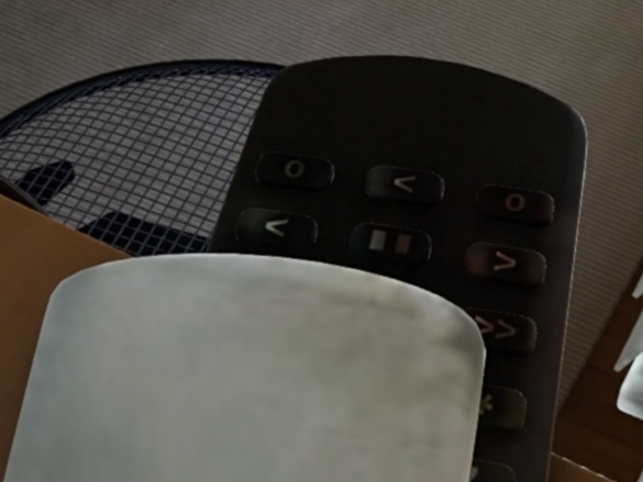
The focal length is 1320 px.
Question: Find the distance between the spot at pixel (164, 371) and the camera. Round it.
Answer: Maybe 13 cm.

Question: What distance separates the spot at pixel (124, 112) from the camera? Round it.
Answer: 126 cm.

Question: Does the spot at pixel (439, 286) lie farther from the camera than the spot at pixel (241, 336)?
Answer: Yes.

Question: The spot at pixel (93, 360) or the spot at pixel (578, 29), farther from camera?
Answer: Probably the spot at pixel (578, 29).

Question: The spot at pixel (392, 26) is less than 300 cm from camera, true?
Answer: Yes.

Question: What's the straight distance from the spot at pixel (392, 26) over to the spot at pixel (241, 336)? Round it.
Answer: Just about 122 cm.

